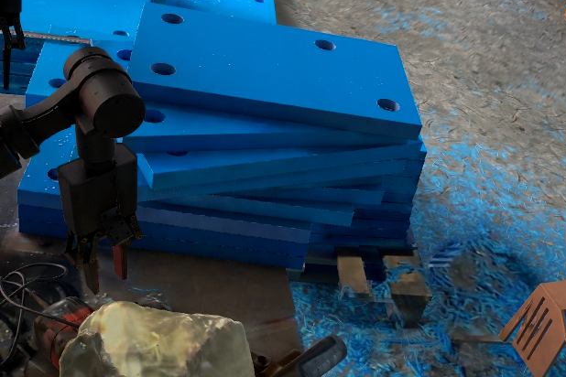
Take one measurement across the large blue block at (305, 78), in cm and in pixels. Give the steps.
Physical size ≈ 49.7 cm
Opposite edges: (131, 48), (413, 97)
Size in pixels = √((413 - 131)² + (97 - 48)²) = 286 px
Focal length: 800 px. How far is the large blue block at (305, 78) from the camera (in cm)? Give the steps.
Distance from the camera = focal length × physical size / size in pixels = 800 × 49.7 / 286 = 139.0 cm
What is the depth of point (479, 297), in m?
2.64
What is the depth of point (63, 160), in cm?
142.1
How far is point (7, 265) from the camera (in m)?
1.32
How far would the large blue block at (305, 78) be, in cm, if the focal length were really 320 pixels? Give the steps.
Distance from the camera = focal length × physical size / size in pixels = 320 × 49.7 / 286 = 55.6 cm
